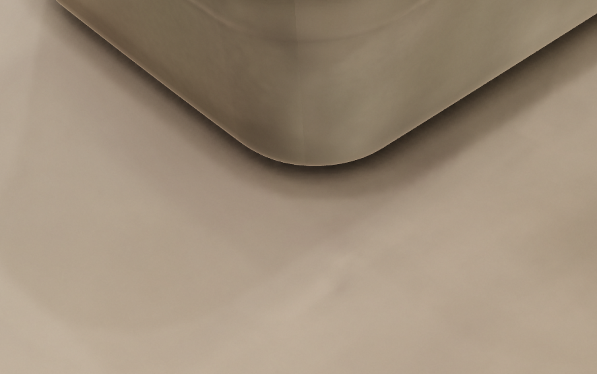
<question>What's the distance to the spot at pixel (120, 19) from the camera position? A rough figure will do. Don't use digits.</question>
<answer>Thirty-seven centimetres.</answer>
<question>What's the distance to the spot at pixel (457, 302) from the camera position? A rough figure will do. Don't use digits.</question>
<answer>Thirty-three centimetres.</answer>
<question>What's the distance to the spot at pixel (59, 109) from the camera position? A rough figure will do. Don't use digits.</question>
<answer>Thirty-seven centimetres.</answer>
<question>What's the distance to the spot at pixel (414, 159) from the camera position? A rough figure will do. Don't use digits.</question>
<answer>Thirty-six centimetres.</answer>
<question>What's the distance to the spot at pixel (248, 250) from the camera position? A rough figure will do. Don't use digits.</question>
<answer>Thirty-four centimetres.</answer>
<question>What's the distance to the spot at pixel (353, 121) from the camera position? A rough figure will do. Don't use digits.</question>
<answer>Thirty-four centimetres.</answer>
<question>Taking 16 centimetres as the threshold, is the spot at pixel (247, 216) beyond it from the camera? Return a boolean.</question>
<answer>True</answer>
